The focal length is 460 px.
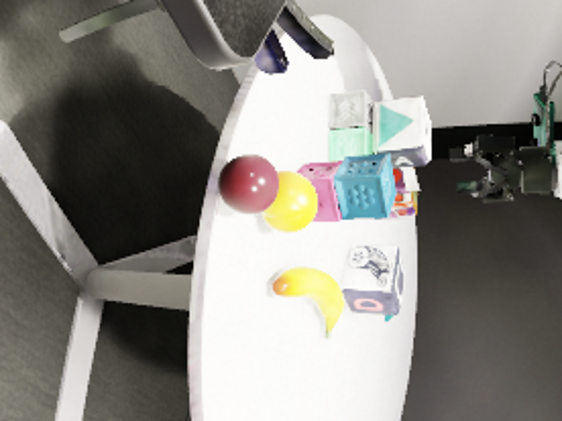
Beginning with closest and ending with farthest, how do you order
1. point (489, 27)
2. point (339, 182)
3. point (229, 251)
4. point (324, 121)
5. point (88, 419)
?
point (229, 251) < point (339, 182) < point (324, 121) < point (88, 419) < point (489, 27)

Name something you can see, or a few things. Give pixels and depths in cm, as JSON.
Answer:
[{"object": "blue building block", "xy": [363, 173], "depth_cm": 48.5}, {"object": "yellow banana", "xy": [312, 281], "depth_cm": 48.9}, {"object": "dark red fruit", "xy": [253, 194], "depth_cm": 36.6}]

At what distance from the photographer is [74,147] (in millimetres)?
1091

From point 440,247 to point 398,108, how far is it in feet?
3.454

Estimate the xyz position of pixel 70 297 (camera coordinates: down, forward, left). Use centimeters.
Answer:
(21.9, 106.4, 53.3)

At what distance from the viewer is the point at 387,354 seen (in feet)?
3.083

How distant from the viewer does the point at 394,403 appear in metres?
1.014

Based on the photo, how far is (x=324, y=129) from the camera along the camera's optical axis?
0.625m

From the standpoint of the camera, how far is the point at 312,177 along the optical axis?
50.9 cm

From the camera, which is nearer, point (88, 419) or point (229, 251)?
point (229, 251)

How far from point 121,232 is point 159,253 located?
0.159 metres

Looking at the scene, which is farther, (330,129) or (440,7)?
(440,7)

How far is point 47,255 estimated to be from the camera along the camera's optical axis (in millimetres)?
1009

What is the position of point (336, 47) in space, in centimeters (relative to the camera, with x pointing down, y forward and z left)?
(-25.7, 69.0, -8.9)

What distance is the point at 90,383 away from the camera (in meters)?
1.097

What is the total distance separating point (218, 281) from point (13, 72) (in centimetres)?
87.0

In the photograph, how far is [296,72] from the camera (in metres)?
0.546

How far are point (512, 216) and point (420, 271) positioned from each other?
40.2 cm
